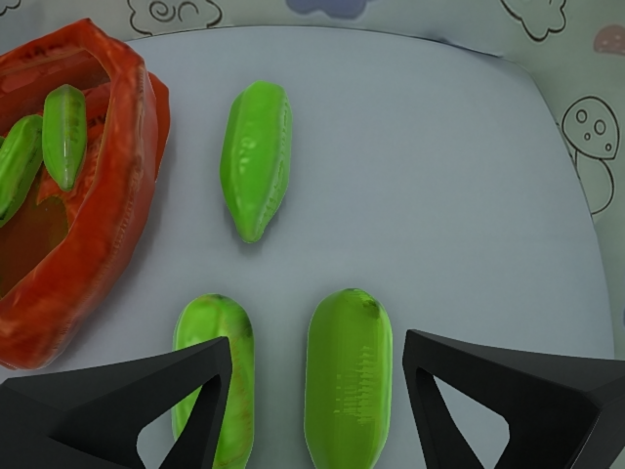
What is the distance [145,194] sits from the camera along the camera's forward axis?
17.5 cm

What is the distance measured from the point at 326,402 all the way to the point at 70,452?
135 mm

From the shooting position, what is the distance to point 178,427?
127 millimetres

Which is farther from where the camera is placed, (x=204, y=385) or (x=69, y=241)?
(x=69, y=241)

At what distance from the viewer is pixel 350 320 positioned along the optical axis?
0.152 m

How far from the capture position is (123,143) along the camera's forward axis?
0.148 metres

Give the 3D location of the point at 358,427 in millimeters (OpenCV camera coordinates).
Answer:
(23, 94, 132)

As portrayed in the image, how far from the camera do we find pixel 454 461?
0.062m

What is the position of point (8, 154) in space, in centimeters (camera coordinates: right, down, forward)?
(-27.0, -7.1, 17.9)

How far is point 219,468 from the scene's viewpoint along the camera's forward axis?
12.3 centimetres

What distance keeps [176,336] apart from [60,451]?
5.50 inches

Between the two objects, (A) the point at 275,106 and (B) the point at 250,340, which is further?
(A) the point at 275,106

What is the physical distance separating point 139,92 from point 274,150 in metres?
0.094

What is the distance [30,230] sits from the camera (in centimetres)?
20.0

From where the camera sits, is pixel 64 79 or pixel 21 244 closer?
pixel 21 244

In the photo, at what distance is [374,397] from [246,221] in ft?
0.391

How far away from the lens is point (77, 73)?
228mm
